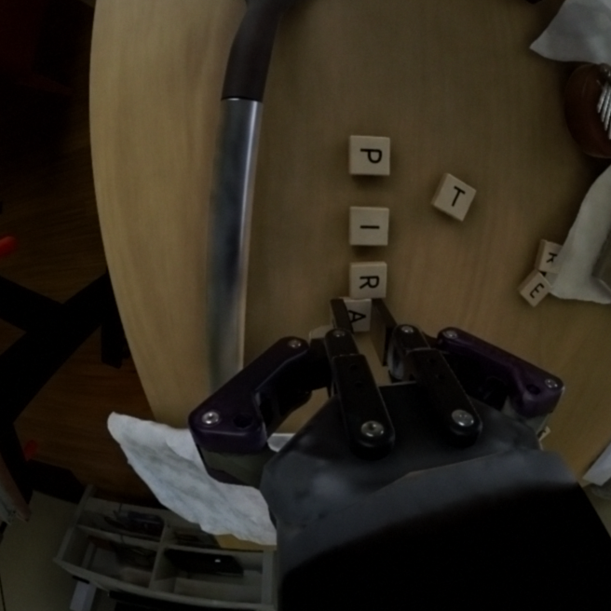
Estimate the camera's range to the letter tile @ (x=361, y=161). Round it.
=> 14 cm.
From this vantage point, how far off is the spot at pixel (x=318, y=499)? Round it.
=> 6 cm.
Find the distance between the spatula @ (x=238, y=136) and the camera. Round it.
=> 11 cm.
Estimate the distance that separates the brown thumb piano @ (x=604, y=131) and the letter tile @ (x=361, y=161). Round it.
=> 16 cm.
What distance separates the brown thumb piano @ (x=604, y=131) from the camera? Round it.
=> 11 cm.
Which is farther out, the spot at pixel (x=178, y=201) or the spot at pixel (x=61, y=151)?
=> The spot at pixel (x=61, y=151).
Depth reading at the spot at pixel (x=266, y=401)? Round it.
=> 11 cm.
